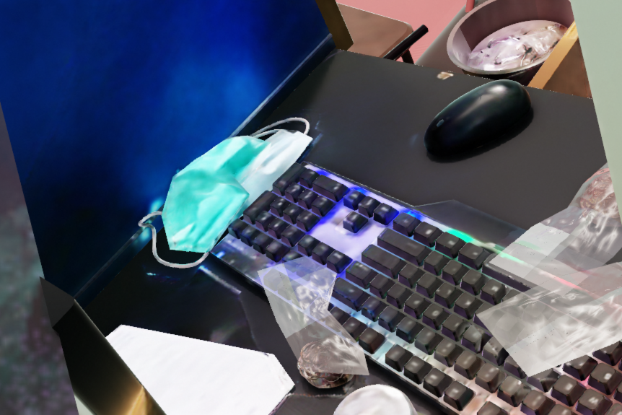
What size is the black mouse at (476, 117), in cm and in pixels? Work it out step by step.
Physical span ≈ 10.0 cm
Endpoints: (424, 144), (528, 92)
Apparent span = sqrt((528 - 424)^2 + (144 - 92)^2) = 116 px
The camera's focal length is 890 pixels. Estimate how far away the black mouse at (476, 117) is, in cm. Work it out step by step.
Depth = focal length * physical span / apparent span = 890 * 10.0 / 116 = 76.7 cm
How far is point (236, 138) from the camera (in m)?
0.885
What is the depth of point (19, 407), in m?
0.311
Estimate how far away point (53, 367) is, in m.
0.373
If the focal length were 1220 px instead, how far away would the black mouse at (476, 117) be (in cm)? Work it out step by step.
Depth = focal length * physical span / apparent span = 1220 * 10.0 / 116 = 105.2 cm
